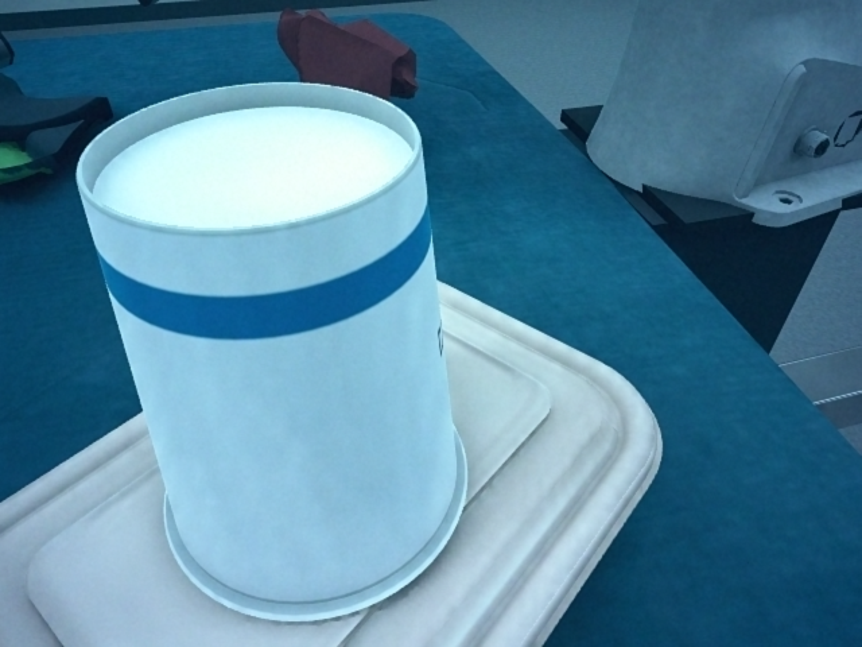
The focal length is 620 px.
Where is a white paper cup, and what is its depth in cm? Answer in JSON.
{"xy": [268, 332], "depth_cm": 8.5}
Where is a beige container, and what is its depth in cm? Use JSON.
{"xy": [595, 556], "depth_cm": 14.9}
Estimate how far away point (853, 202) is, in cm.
37.8
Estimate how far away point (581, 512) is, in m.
0.153
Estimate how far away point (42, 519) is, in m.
0.144
